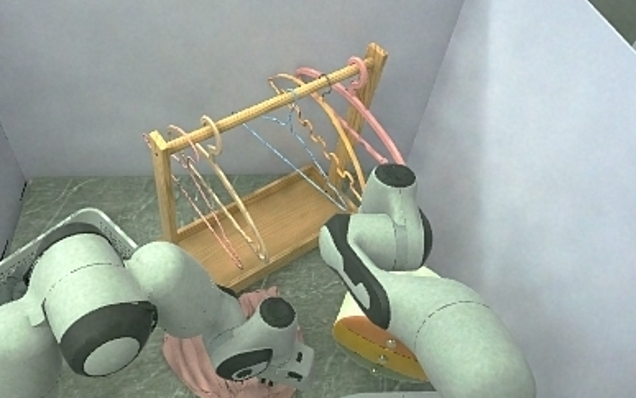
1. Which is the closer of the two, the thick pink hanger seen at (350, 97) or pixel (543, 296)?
Pixel (543, 296)
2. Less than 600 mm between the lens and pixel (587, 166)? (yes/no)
No
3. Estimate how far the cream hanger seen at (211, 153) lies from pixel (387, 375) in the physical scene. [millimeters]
663 mm
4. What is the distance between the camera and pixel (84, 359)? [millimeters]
583 mm
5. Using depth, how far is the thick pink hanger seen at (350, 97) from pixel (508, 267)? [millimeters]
490 mm
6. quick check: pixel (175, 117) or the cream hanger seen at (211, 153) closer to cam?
The cream hanger seen at (211, 153)
